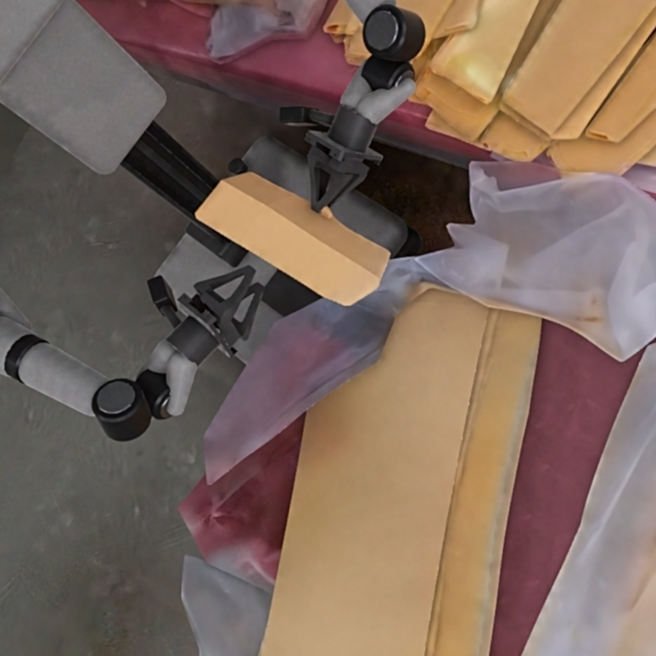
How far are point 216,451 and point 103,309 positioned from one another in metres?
1.038

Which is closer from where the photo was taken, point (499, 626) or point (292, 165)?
point (499, 626)

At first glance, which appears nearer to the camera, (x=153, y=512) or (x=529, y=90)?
(x=529, y=90)

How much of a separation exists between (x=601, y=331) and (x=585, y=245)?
131 millimetres

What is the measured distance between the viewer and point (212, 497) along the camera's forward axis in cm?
144.1

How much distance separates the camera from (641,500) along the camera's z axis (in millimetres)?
1136

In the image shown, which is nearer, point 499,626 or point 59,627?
point 499,626

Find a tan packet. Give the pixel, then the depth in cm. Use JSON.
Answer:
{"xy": [351, 270], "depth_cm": 105.0}

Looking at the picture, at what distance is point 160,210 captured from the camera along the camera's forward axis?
229.1cm

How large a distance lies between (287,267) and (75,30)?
432mm

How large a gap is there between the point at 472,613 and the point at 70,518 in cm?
129.7

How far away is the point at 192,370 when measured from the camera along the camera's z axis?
106.5 centimetres

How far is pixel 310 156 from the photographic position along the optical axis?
110.0 cm

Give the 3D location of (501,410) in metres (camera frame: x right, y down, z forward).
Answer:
(0.265, 0.125, 1.254)

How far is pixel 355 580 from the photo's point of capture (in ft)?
4.091

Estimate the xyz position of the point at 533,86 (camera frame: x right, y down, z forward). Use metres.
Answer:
(0.307, -0.362, 1.226)

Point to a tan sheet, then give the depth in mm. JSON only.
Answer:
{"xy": [329, 557], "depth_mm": 1280}

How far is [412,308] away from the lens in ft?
4.507

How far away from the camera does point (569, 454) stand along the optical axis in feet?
4.119

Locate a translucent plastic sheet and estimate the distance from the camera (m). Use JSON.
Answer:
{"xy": [638, 523], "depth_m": 1.127}
